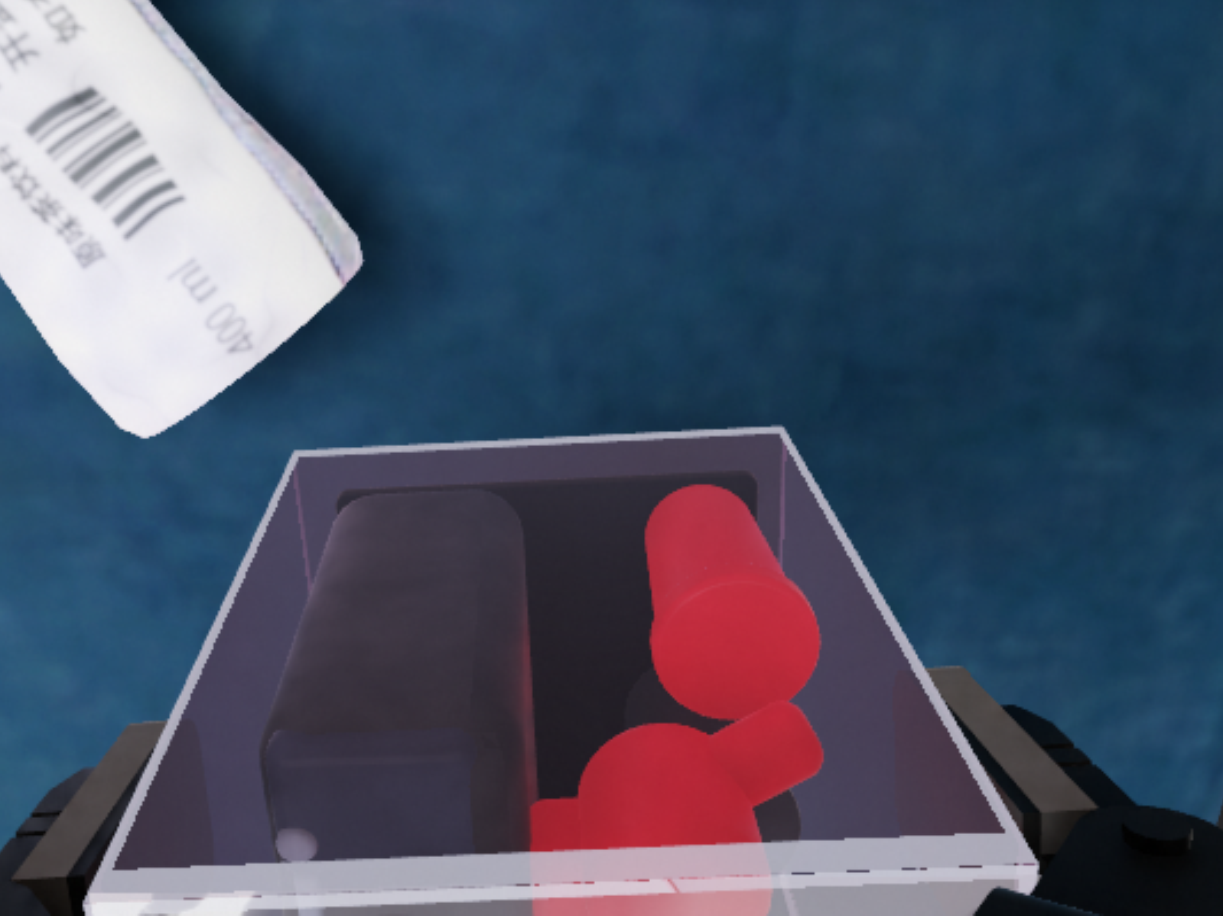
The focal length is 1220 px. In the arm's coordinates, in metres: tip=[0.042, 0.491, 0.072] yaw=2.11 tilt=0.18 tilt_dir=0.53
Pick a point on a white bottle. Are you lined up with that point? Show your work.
White bottle: at (113, 168)
Spot straight below the gripper: (536, 562)
Gap right in the image ~ -0.071 m
Gap up in the image ~ 0.062 m
Image right, in the arm's axes = (cos(yaw), sin(yaw)) = (cos(2.11), sin(2.11)) = (-0.513, 0.858)
Image up, in the arm's axes = (-sin(yaw), cos(yaw)) = (-0.858, -0.513)
Move = gap right * image right + gap up * image up = -0.071 * (-0.513, 0.858) + 0.062 * (-0.858, -0.513) = (-0.017, -0.093) m
Goal = tip + move = (0.042, 0.491) + (-0.017, -0.093) = (0.025, 0.398) m
Distance to move = sqrt((-0.017)**2 + (-0.093)**2) = 0.095 m
Lined up (within 0.02 m)? 0.095 >= 0.02, so no
